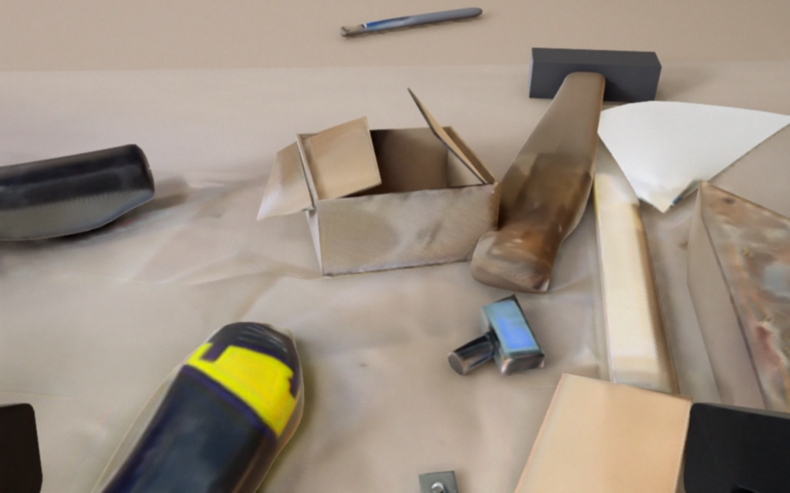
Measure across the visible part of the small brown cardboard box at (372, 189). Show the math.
Actual span ≈ 9.3 cm
Endpoints: (310, 133), (451, 261)
Span in the image = √((451 − 310)² + (261 − 133)²) = 190 px
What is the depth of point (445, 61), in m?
0.534
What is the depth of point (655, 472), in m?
0.217
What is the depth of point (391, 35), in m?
0.577
